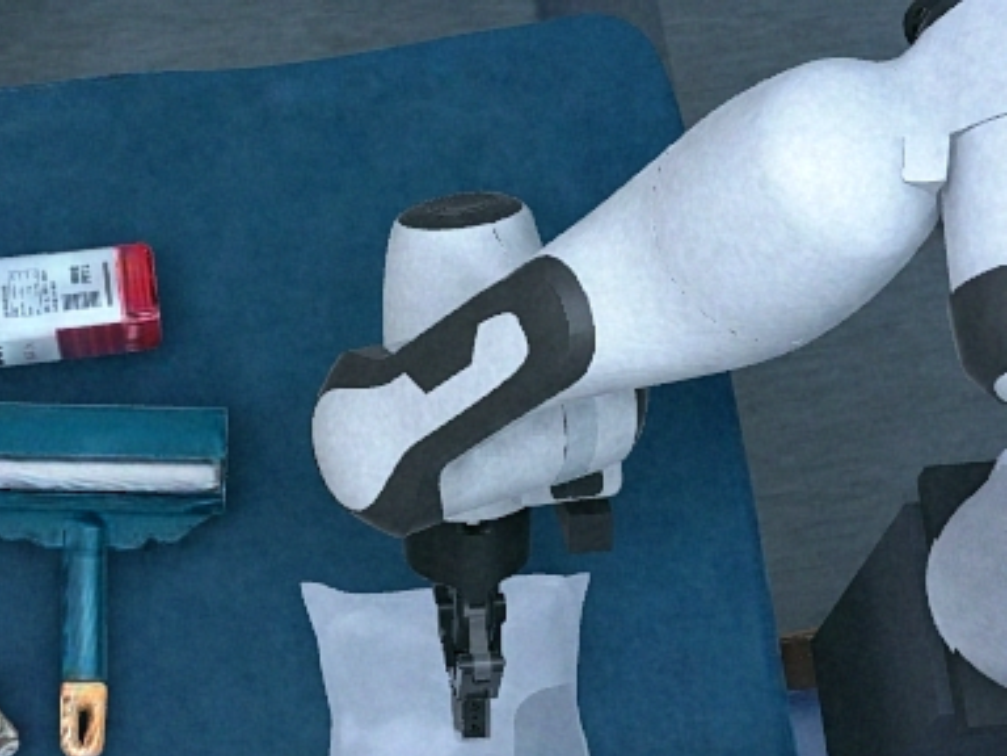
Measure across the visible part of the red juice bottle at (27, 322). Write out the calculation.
True span: about 7.0 cm
Edges: (20, 254), (32, 361)
Span in the image = sqrt((32 - 20)^2 + (361 - 254)^2) = 108 px
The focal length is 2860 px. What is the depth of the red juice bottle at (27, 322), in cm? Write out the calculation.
Depth = focal length * true span / span in the image = 2860 * 7.0 / 108 = 185.4 cm
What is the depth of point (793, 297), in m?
1.233
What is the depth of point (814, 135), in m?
1.188
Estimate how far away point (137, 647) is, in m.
1.794
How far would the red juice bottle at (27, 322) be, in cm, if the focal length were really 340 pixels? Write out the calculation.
Depth = focal length * true span / span in the image = 340 * 7.0 / 108 = 22.0 cm
